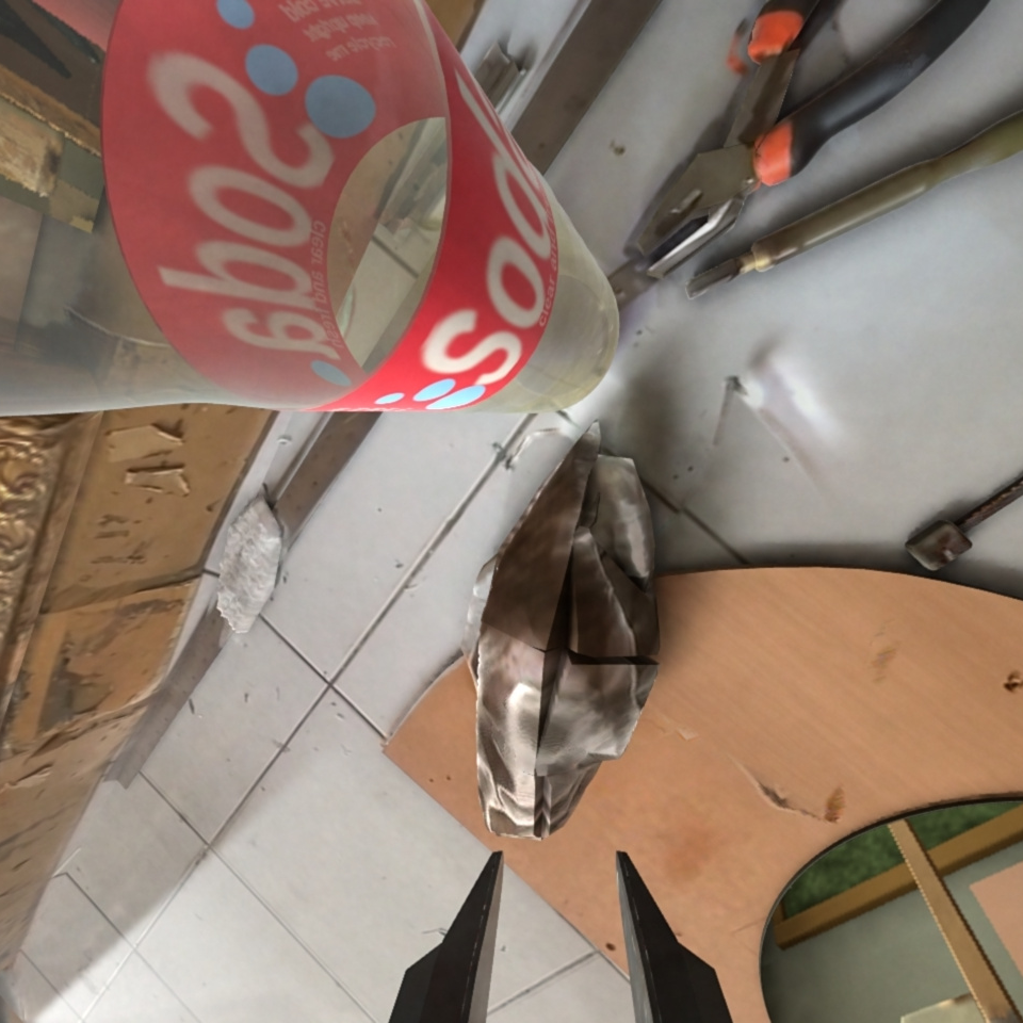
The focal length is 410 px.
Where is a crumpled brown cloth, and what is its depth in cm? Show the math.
Position in the image: (561, 564)
Edge pixels: (551, 471), (570, 816)
Size in the image = sqrt((570 - 551)^2 + (816 - 471)^2) = 346 px
True size: about 18.4 cm
Distance from the camera = focal length * true size / size in the image = 410 * 18.4 / 346 = 21.8 cm
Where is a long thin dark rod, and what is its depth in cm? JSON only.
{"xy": [942, 545], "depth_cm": 20.6}
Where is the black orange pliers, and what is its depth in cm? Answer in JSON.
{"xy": [938, 29], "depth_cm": 16.6}
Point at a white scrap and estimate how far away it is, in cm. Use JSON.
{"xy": [255, 577], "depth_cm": 34.1}
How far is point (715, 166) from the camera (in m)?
0.20
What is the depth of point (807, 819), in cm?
25.5
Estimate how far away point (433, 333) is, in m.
0.08
